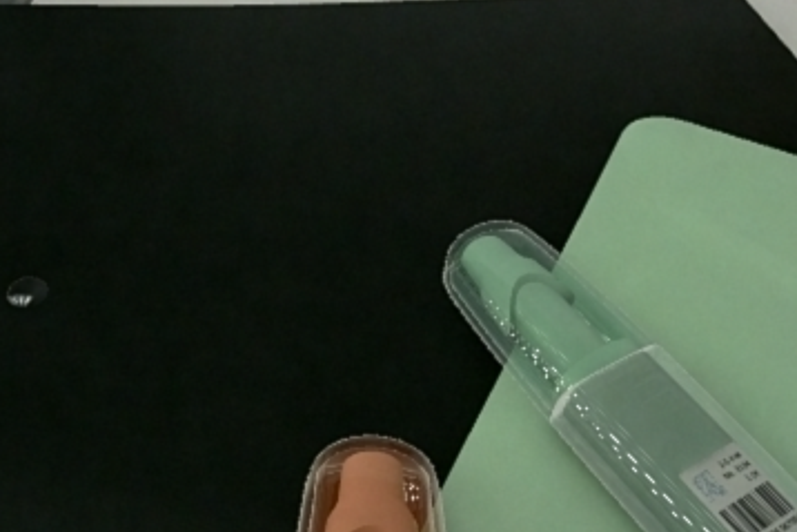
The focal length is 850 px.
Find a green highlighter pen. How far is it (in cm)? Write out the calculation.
Position in the image: (691, 479)
Endpoints: (641, 525), (744, 429)
Size in pixels = √((744 − 641)² + (525 − 429)²) = 141 px
Real size ≈ 2.5 cm
Distance from the camera = focal length × real size / size in pixels = 850 × 2.5 / 141 = 15.1 cm
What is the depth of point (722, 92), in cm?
24.2
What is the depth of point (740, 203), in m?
0.205
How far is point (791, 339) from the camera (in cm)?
17.7
